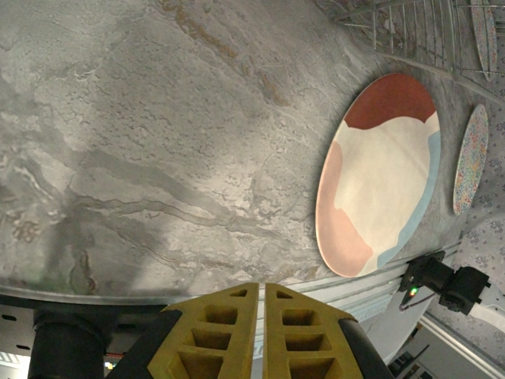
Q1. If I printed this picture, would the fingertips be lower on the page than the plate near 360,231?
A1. yes

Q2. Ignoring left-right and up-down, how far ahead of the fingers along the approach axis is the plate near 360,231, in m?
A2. 0.16m

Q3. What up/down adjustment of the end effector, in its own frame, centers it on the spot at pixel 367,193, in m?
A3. 0.03m down

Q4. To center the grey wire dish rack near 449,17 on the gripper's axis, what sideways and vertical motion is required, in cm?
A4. 9cm to the right / 12cm up

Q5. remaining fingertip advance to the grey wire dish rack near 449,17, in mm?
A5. 37mm

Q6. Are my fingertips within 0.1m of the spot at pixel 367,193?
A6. no

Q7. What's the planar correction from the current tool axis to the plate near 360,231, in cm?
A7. 11cm to the right / 7cm down

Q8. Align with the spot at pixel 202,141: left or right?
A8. left

